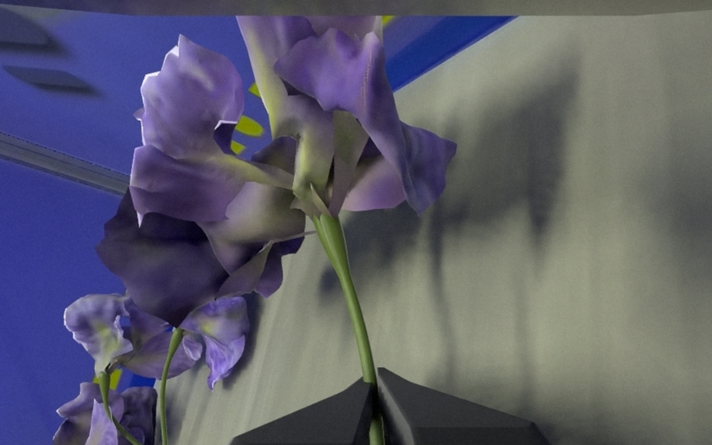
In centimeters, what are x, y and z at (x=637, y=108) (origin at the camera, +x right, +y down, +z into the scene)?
(9.0, -3.7, 10.7)

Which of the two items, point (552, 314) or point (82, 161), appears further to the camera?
point (82, 161)

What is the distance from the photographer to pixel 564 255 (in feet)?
0.363

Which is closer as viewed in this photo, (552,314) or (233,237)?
(552,314)

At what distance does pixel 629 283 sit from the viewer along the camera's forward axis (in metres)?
0.094

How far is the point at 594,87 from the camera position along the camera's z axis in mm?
121

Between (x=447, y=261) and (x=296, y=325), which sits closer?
(x=447, y=261)

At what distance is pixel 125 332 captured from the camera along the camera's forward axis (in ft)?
1.208

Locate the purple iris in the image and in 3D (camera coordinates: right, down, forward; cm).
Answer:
(212, 240), at (-5.7, 0.7, 13.9)

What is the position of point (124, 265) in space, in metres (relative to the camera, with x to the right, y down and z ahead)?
(-0.080, 0.015, 0.122)

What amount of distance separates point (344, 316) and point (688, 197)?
157mm

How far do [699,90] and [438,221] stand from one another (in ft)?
0.319

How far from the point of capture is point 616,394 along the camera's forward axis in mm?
88

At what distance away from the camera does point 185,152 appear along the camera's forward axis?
0.451 feet

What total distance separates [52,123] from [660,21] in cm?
57.2

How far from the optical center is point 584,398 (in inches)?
3.69

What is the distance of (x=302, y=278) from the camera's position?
25.6 cm

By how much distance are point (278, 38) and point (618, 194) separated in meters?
0.111
